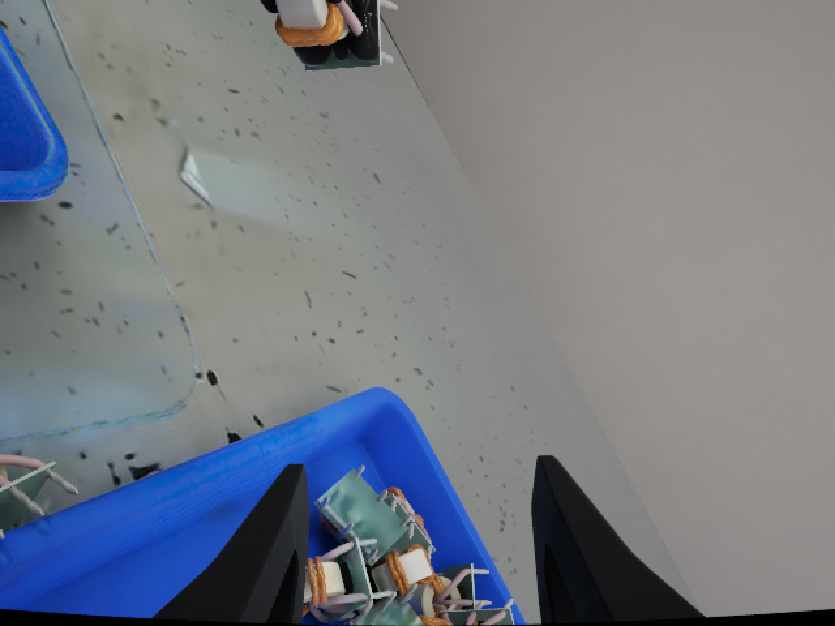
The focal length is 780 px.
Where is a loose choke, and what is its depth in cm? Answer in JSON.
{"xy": [21, 488], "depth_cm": 22.8}
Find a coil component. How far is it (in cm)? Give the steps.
Location: (369, 511)
Edges: (333, 486), (390, 546)
Size in pixels = sqrt((390 - 333)^2 + (546 - 486)^2) = 83 px
True size: about 3.6 cm
Depth = focal length * true size / size in pixels = 780 * 3.6 / 83 = 33.8 cm
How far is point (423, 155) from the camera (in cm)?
81.3
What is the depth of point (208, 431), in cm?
34.2
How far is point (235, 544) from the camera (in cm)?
11.2
